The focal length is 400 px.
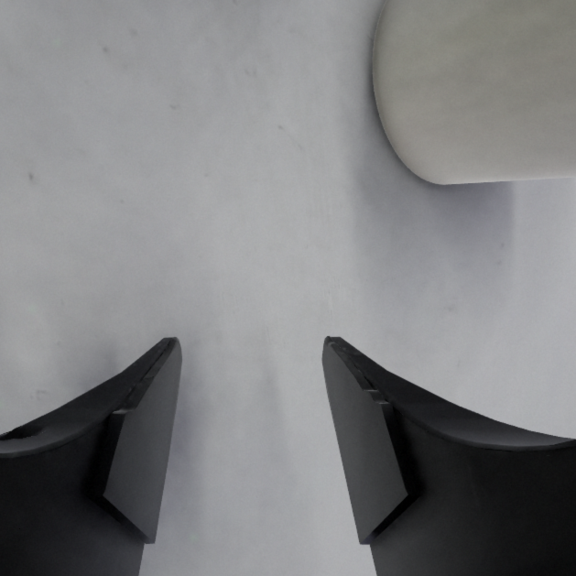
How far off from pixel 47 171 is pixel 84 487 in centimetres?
15.6

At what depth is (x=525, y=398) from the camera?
46.9 cm

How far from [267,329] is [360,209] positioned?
0.363ft

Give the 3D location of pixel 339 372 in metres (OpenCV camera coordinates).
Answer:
(0.014, 0.025, 0.125)

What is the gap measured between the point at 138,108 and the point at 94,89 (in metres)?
0.022

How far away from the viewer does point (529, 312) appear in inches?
17.89

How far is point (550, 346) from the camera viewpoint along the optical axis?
491mm

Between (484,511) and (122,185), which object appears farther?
(122,185)

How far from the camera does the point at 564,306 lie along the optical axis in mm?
500

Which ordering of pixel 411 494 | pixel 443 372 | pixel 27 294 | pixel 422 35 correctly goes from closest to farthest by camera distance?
1. pixel 411 494
2. pixel 27 294
3. pixel 422 35
4. pixel 443 372

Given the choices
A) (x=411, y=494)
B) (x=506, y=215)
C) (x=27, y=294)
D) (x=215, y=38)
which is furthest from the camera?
(x=506, y=215)

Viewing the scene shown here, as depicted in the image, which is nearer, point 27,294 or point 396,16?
point 27,294

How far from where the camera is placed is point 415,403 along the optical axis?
90mm

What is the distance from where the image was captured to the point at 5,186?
0.531 ft

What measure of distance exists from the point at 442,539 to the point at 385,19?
0.303 metres

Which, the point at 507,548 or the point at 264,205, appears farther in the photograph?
the point at 264,205

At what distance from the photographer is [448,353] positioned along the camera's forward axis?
0.376m

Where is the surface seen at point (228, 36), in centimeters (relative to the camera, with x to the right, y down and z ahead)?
(-3.5, -14.1, 21.9)

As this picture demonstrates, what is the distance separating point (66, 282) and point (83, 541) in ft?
0.464

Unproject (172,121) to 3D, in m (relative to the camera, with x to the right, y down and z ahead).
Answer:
(-0.063, -0.089, 0.204)

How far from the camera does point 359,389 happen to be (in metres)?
0.105

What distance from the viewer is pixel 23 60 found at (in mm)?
161

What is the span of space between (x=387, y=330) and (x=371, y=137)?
144 millimetres
